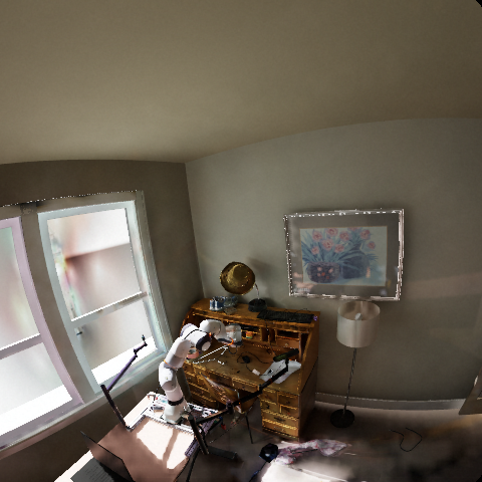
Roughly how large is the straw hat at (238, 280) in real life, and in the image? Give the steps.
Real size ≈ 29.0 cm
Edges: (225, 267), (249, 291)
Size in pixels = √((249 - 225)² + (291 - 267)²) = 34 px
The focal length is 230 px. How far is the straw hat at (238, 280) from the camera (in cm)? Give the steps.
Distance = focal length · real size / size in pixels = 230 · 29.0 / 34 = 196.2 cm
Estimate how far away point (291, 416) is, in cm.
150.7
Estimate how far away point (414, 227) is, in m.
1.33
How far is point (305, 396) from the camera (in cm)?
155.2
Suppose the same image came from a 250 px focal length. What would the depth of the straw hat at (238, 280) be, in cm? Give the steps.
Distance = focal length · real size / size in pixels = 250 · 29.0 / 34 = 213.2 cm
